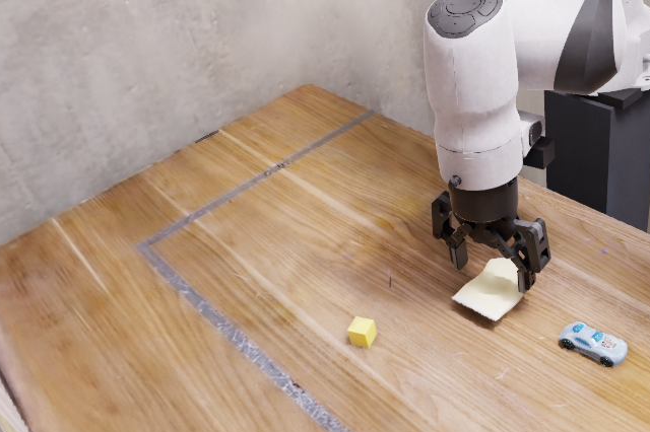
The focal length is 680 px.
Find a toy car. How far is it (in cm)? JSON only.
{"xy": [598, 346], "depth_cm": 74.0}
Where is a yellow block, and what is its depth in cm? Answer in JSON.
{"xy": [358, 337], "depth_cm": 81.9}
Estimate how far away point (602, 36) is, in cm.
63.5
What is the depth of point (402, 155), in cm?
112.6
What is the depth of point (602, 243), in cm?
88.1
